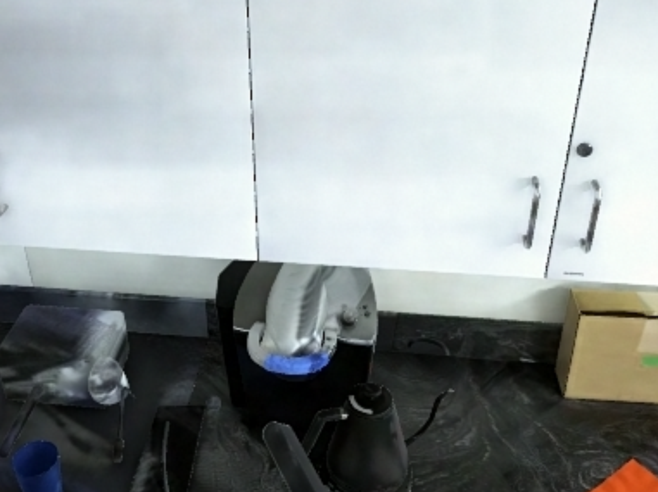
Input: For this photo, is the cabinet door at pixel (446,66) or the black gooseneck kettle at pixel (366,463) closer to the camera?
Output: The cabinet door.
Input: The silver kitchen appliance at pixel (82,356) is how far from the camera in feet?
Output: 5.3 feet.
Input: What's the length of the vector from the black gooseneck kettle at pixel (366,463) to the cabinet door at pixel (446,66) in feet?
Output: 2.3 feet.
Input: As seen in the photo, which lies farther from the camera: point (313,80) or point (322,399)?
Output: Point (322,399).
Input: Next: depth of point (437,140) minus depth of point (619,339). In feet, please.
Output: -1.5 feet.
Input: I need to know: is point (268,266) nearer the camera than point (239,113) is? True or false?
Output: False.
